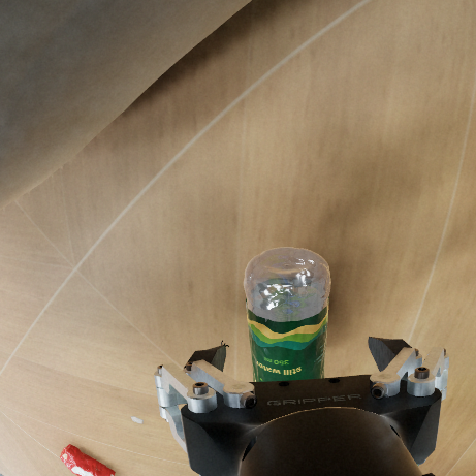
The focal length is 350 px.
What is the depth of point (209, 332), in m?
0.281
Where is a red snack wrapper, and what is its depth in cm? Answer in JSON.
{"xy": [77, 468], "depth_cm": 39.1}
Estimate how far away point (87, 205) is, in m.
0.238
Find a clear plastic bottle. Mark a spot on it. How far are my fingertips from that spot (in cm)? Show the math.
Where the fingertips would meet: pixel (296, 343), depth ~ 22.8 cm
Clear plastic bottle: pixel (300, 280), depth ~ 19.7 cm
Forward = object depth - fingertip depth = 19.7 - 22.8 = -3.1 cm
Right of the fingertips ~ 0.1 cm
Down from the fingertips ~ -4.5 cm
Total distance = sqrt(forward**2 + right**2 + down**2) = sqrt((-3.1)**2 + 0.1**2 + (-4.5)**2) = 5.5 cm
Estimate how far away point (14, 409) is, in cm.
39.3
